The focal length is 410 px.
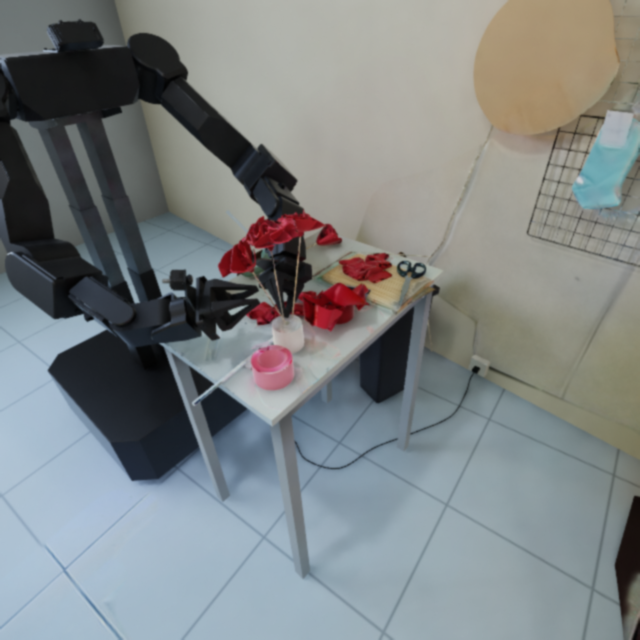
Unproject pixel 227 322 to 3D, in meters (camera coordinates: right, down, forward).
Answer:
(-0.164, 0.004, 0.729)

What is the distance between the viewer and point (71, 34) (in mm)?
803

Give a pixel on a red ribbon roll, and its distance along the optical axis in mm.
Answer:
(327, 303), 860 mm

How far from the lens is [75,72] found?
882 mm

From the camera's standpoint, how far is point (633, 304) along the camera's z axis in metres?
1.18

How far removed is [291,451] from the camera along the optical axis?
79.4cm

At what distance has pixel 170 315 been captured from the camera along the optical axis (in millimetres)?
708

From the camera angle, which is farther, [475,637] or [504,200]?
[504,200]

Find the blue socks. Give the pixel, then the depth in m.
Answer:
(624, 142), 0.976 m

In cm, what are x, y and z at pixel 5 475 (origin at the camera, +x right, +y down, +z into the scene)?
(-108.9, 53.8, 142.2)

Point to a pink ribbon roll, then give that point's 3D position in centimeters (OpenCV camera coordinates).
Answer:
(284,361), at (-6.3, 7.3, 72.3)

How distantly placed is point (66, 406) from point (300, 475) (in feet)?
3.33

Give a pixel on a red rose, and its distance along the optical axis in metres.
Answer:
(243, 259), 0.663 metres

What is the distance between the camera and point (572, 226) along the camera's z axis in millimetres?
1209

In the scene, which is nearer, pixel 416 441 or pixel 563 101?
pixel 563 101

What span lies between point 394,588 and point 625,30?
4.881ft

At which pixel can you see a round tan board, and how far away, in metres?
[526,49], 1.033 metres

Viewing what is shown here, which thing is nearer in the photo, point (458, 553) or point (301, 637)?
point (301, 637)

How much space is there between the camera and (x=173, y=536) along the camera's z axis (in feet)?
4.05

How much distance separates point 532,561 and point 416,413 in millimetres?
574

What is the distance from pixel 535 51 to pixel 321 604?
151.6cm

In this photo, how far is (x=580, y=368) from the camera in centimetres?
138.4
